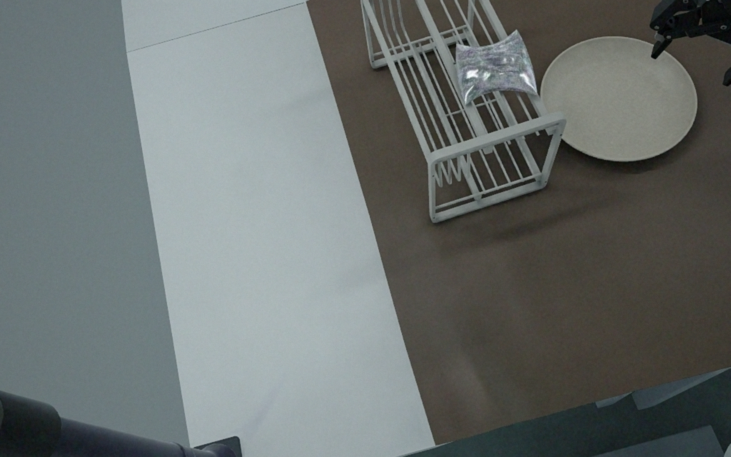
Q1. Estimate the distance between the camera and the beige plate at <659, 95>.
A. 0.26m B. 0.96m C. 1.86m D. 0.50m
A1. B. 0.96m

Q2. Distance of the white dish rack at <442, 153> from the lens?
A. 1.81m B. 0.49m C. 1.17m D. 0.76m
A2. D. 0.76m

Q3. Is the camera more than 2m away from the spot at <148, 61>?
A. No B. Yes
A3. A. No

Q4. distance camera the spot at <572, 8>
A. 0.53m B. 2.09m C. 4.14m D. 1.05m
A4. D. 1.05m

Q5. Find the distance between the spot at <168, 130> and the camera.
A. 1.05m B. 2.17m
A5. A. 1.05m

